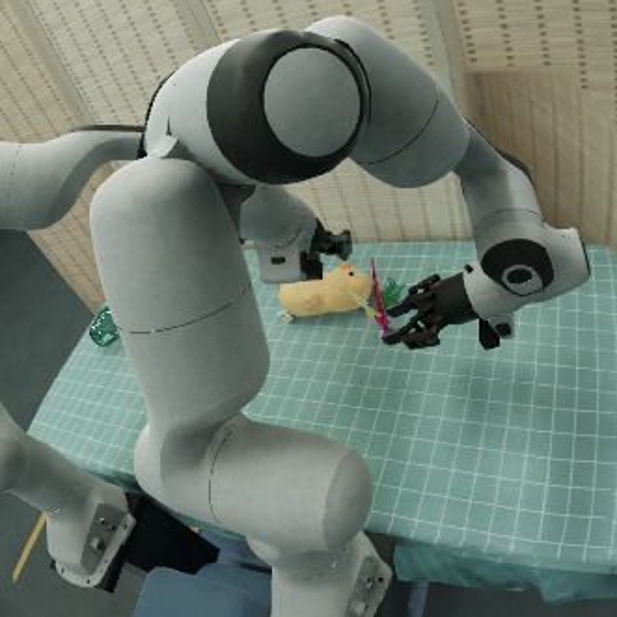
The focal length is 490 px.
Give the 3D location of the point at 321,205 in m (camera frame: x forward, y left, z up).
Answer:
(1.208, -0.033, 0.256)

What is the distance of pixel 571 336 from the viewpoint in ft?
2.782

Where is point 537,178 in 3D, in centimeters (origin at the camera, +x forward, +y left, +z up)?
(96.3, -49.1, 29.5)

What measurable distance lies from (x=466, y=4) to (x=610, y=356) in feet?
2.271

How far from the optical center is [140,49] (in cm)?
98.4

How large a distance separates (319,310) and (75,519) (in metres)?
0.646

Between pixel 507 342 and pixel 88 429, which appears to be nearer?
pixel 507 342

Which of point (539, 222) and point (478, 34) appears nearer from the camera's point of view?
point (539, 222)

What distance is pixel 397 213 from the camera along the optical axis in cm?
115.6

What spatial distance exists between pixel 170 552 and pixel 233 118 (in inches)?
38.25

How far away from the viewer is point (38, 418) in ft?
3.844

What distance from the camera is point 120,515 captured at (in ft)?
2.710

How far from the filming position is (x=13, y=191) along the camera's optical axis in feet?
1.605

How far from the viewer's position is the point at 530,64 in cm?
79.3

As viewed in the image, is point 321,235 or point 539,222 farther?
point 321,235

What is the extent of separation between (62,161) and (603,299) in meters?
0.973

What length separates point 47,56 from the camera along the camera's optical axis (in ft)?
3.447

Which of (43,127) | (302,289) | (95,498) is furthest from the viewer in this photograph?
(43,127)

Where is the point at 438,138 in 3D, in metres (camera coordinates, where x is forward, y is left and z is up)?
(0.398, -0.111, 0.149)

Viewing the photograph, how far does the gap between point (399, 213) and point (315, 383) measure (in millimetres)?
471

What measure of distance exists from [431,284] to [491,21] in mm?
513

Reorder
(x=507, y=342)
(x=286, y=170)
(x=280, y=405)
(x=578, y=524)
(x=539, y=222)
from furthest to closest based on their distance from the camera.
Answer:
1. (x=280, y=405)
2. (x=507, y=342)
3. (x=578, y=524)
4. (x=539, y=222)
5. (x=286, y=170)

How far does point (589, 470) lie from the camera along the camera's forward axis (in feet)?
2.169
